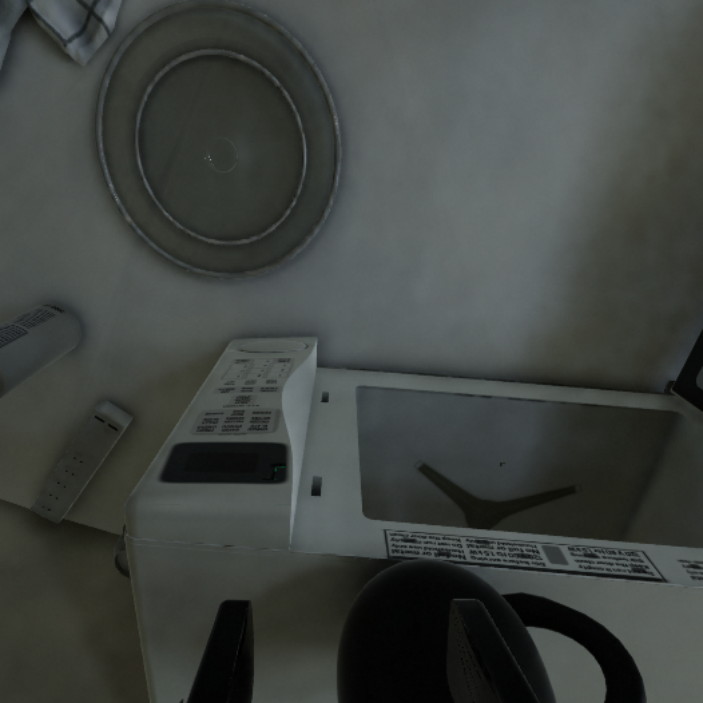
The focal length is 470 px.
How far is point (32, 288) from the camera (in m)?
0.533
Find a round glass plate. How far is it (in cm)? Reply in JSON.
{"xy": [207, 151], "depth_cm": 45.2}
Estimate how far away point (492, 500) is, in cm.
56.8
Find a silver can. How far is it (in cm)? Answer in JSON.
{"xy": [14, 353], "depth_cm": 43.8}
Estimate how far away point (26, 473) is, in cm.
65.2
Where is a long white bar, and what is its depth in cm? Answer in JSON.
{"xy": [84, 459], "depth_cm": 60.2}
